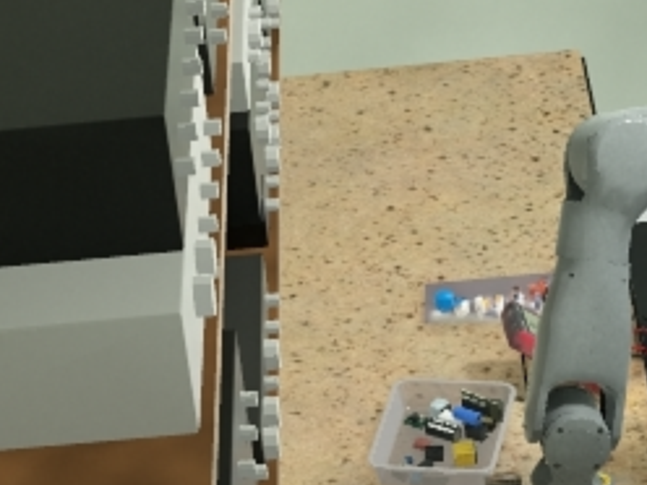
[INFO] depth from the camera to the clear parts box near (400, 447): 3.53 metres
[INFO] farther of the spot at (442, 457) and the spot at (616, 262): the spot at (442, 457)
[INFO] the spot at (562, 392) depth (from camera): 3.07 metres
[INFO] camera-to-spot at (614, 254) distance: 3.03 metres
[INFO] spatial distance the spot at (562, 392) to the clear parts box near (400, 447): 0.50 metres
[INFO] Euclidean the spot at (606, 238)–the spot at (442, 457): 0.57 metres
